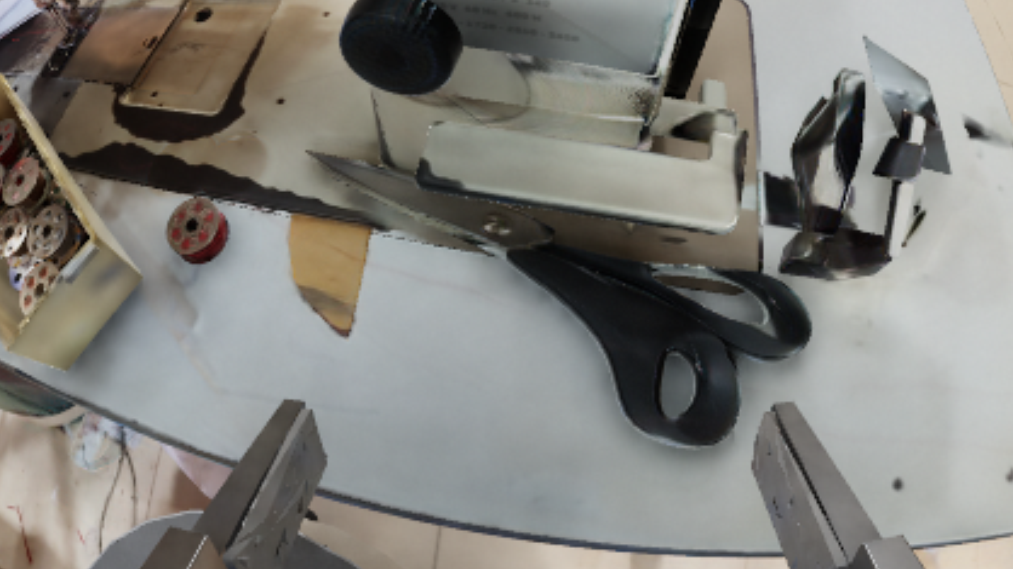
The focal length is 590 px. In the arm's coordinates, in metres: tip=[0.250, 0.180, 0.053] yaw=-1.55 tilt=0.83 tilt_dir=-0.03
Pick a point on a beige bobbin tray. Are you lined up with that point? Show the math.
Beige bobbin tray: at (78, 296)
Going straight down, the gripper lands at: (529, 471)
Offset right in the picture ~ -0.176 m
Offset up in the picture ~ 0.043 m
Picture right, in the arm's axes = (cos(yaw), sin(yaw)) = (cos(-1.55), sin(-1.55)) = (0.021, -1.000)
Picture up, in the arm's axes = (-sin(yaw), cos(yaw)) = (1.000, 0.021)
Move = offset right * picture right + offset up * picture up = -0.176 * (0.021, -1.000) + 0.043 * (1.000, 0.021) = (0.039, 0.177) m
Goal = tip + move = (0.250, 0.180) + (0.039, 0.177) = (0.289, 0.357) m
Distance to move = sqrt(0.039**2 + 0.177**2) = 0.181 m
Lined up (within 0.02 m)? 0.181 >= 0.02, so no
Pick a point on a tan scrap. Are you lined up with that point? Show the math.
Tan scrap: at (325, 243)
Going straight down, the gripper lands at: (529, 471)
Offset right in the picture ~ -0.081 m
Offset up in the picture ~ 0.083 m
Picture right, in the arm's axes = (cos(yaw), sin(yaw)) = (cos(-1.55), sin(-1.55)) = (0.021, -1.000)
Picture up, in the arm's axes = (-sin(yaw), cos(yaw)) = (1.000, 0.021)
Move = offset right * picture right + offset up * picture up = -0.081 * (0.021, -1.000) + 0.083 * (1.000, 0.021) = (0.081, 0.083) m
Goal = tip + move = (0.250, 0.180) + (0.081, 0.083) = (0.331, 0.263) m
Distance to move = sqrt(0.081**2 + 0.083**2) = 0.116 m
Lined up (within 0.02 m)? 0.116 >= 0.02, so no
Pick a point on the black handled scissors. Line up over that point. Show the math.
Black handled scissors: at (636, 340)
Going straight down, the gripper lands at: (529, 471)
Offset right in the picture ~ 0.037 m
Offset up in the picture ~ 0.044 m
Picture right, in the arm's axes = (cos(yaw), sin(yaw)) = (cos(-1.55), sin(-1.55)) = (0.021, -1.000)
Picture up, in the arm's axes = (-sin(yaw), cos(yaw)) = (1.000, 0.021)
Move = offset right * picture right + offset up * picture up = 0.037 * (0.021, -1.000) + 0.044 * (1.000, 0.021) = (0.045, -0.036) m
Goal = tip + move = (0.250, 0.180) + (0.045, -0.036) = (0.295, 0.144) m
Distance to move = sqrt(0.045**2 + (-0.036)**2) = 0.058 m
Already lined up (within 0.02 m)? 0.058 >= 0.02, so no
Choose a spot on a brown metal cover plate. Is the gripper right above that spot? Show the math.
Brown metal cover plate: at (127, 27)
Going straight down, the gripper lands at: (529, 471)
Offset right in the picture ~ -0.247 m
Offset up in the picture ~ 0.217 m
Picture right, in the arm's axes = (cos(yaw), sin(yaw)) = (cos(-1.55), sin(-1.55)) = (0.021, -1.000)
Picture up, in the arm's axes = (-sin(yaw), cos(yaw)) = (1.000, 0.021)
Move = offset right * picture right + offset up * picture up = -0.247 * (0.021, -1.000) + 0.217 * (1.000, 0.021) = (0.212, 0.252) m
Goal = tip + move = (0.250, 0.180) + (0.212, 0.252) = (0.462, 0.432) m
Distance to move = sqrt(0.212**2 + 0.252**2) = 0.329 m
Lined up (within 0.02 m)? 0.329 >= 0.02, so no
